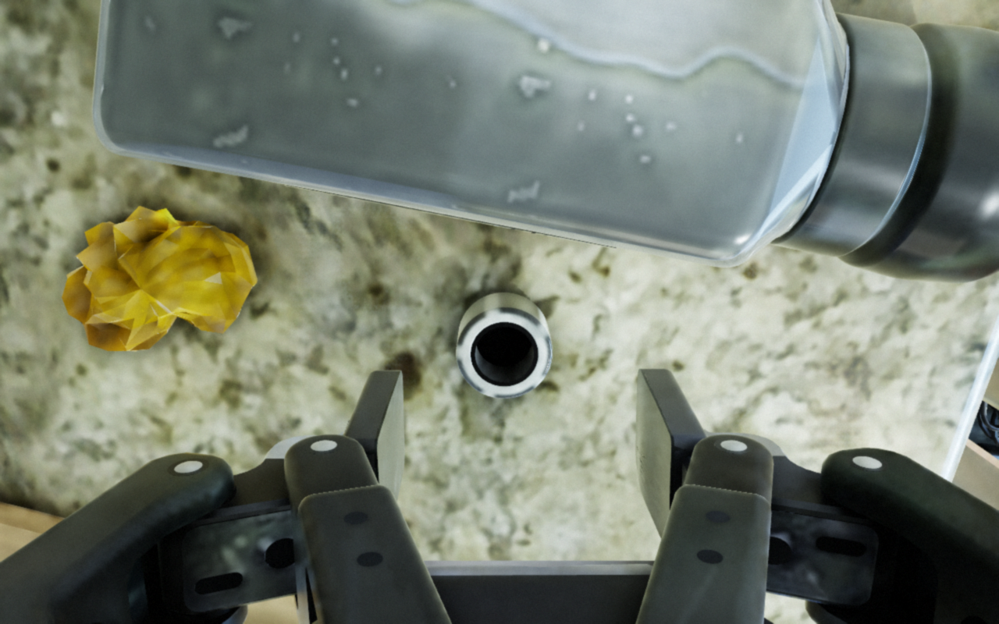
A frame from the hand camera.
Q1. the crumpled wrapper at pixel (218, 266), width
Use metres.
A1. 0.031 m.

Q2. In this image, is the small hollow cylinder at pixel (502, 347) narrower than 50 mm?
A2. Yes.

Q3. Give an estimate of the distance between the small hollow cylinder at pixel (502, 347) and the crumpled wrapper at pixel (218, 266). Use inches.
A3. 2.8 in.

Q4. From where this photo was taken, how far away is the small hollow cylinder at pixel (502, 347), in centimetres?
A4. 20.8 cm.

